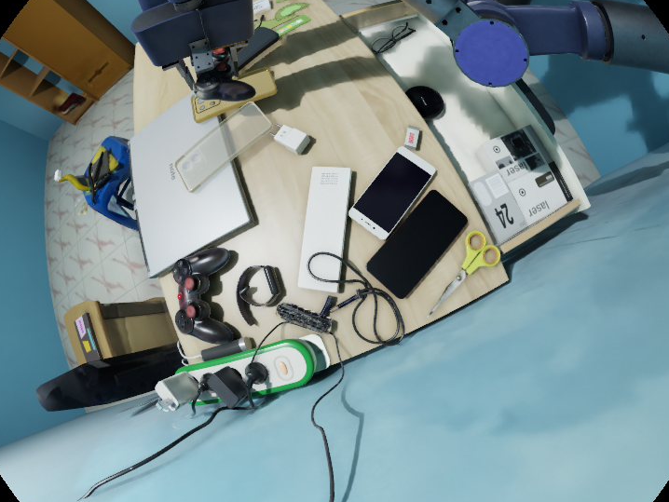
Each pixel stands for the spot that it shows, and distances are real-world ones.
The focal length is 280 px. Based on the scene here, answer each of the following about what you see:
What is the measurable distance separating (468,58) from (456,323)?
327 mm

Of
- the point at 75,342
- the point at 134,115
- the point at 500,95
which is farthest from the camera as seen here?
the point at 75,342

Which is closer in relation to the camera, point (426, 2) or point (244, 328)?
point (426, 2)

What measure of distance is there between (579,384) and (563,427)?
0.04m

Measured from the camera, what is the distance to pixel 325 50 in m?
0.46

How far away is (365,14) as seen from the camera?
0.50 metres

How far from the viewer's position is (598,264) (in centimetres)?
22.4

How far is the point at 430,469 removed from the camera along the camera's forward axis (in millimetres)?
116

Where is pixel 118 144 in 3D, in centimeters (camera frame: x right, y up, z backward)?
(-92.6, 46.2, -87.2)

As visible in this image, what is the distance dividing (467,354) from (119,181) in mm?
1332

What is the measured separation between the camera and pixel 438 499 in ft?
0.30

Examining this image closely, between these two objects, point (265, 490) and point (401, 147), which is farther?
point (401, 147)

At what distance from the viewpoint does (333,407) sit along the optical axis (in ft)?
0.89

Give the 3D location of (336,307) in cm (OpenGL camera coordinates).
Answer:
(0.3, -8.2, -39.3)

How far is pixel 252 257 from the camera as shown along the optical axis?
16.83 inches

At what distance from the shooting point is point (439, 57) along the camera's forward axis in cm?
51.9

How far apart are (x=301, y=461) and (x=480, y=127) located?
0.63 meters
